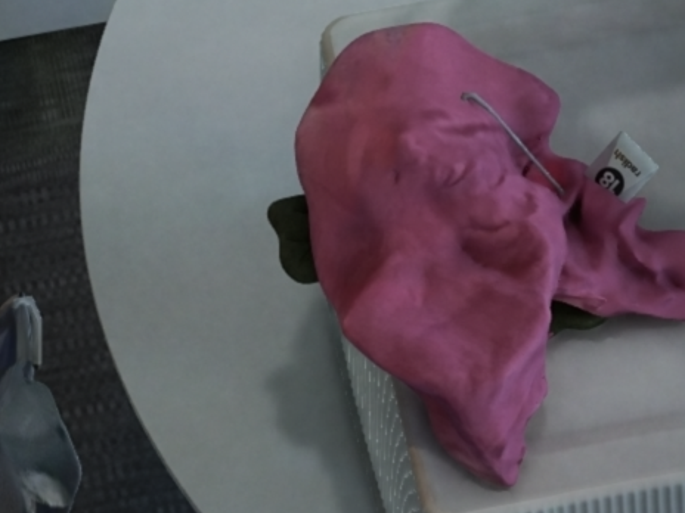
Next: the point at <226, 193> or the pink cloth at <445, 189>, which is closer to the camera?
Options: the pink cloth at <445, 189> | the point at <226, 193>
the pink cloth at <445, 189>
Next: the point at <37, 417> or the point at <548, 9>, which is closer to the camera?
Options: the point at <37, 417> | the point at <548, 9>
the point at <37, 417>
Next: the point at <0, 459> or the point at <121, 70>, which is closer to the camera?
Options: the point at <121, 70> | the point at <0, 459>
the point at <0, 459>
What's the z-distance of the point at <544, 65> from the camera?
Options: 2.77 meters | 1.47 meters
1.47 meters
